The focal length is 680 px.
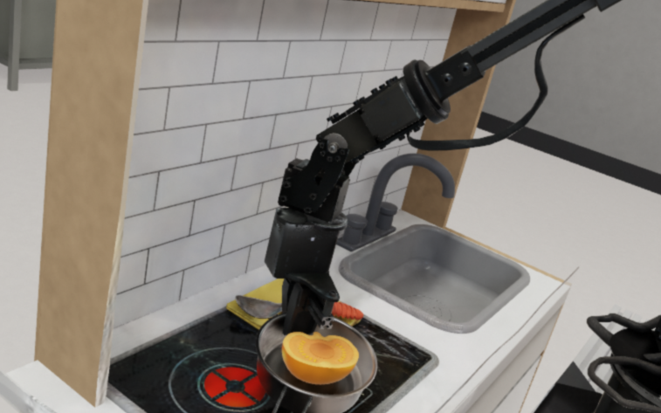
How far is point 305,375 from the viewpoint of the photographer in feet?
1.701

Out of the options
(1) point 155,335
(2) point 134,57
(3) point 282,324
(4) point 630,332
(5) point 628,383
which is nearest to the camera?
(2) point 134,57

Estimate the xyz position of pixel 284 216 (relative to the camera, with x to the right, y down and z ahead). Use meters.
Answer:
(-0.035, 0.008, 0.513)

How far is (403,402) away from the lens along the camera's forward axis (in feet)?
1.966

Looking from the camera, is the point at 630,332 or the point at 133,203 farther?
the point at 133,203

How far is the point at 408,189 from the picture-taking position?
1016mm

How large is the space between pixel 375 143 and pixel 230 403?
0.783 feet

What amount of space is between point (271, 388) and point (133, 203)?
192 millimetres

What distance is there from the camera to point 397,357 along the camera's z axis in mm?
655

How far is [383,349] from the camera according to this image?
0.662m

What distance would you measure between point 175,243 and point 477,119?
0.487 metres

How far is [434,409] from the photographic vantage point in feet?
1.967

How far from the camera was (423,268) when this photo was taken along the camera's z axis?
97.8 centimetres

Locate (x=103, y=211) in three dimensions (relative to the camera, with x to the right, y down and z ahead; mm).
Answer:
(-155, 4, 463)

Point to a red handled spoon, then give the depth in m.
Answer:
(268, 309), 0.666 m

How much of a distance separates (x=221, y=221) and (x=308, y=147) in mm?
140

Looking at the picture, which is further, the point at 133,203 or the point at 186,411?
the point at 133,203

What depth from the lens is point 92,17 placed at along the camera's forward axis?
16.84 inches

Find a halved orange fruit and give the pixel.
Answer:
(332, 356)
